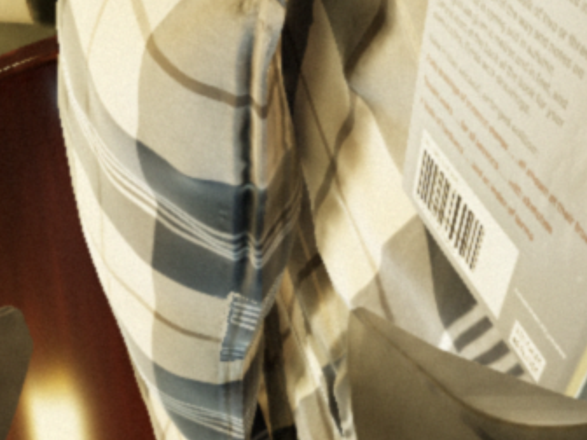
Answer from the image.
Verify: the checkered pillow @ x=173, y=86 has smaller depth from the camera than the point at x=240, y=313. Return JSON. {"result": true}
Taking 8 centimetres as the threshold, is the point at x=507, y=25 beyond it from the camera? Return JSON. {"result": true}
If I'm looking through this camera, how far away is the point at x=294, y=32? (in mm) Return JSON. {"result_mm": 466}
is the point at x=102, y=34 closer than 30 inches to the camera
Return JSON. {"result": true}
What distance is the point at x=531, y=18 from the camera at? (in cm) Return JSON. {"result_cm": 16.9}
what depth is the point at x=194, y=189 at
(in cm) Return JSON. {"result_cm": 43.6}
